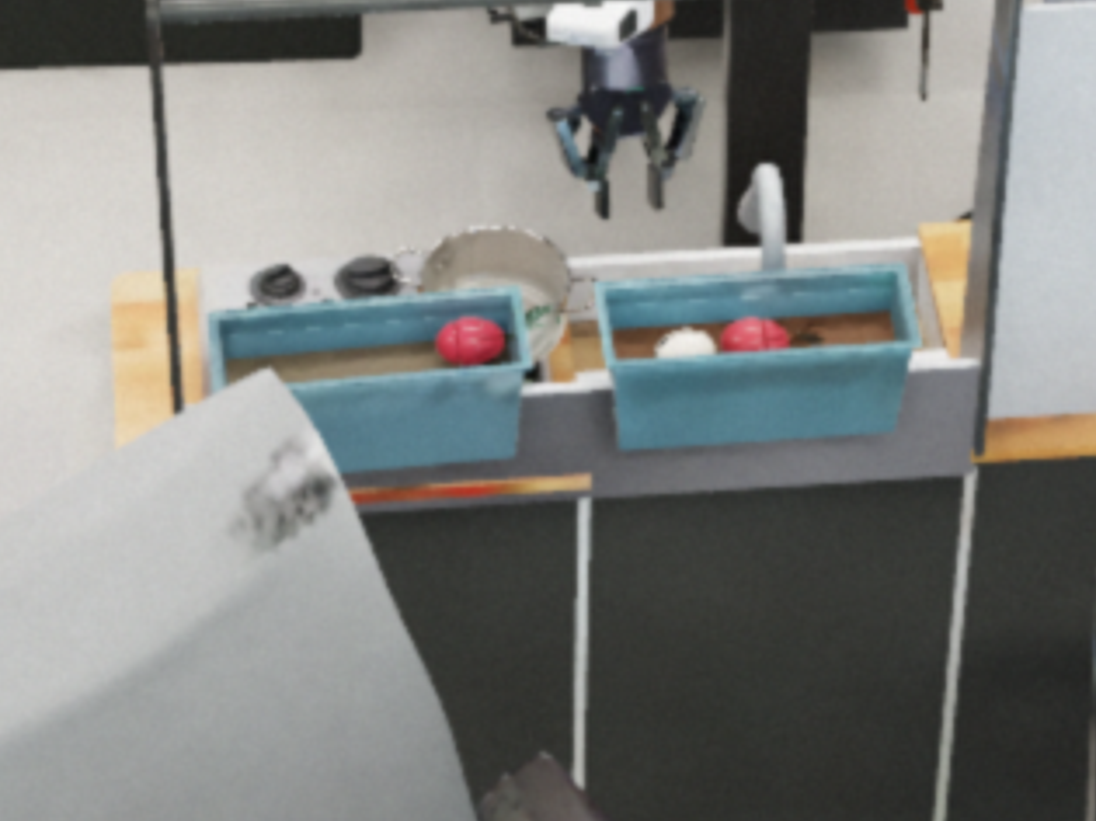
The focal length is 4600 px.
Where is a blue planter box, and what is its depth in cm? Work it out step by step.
Location: (694, 387)
Endpoints: (606, 366), (922, 345)
Size in pixels = sqrt((922 - 606)**2 + (366 - 345)**2) = 317 px
Physical size ~ 26.0 cm
Depth = focal length * physical size / size in pixels = 4600 * 26.0 / 317 = 377.3 cm
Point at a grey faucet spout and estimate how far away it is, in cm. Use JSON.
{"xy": [770, 189], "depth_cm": 383.6}
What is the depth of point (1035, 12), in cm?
363.7
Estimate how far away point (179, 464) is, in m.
3.27
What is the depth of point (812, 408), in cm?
382.7
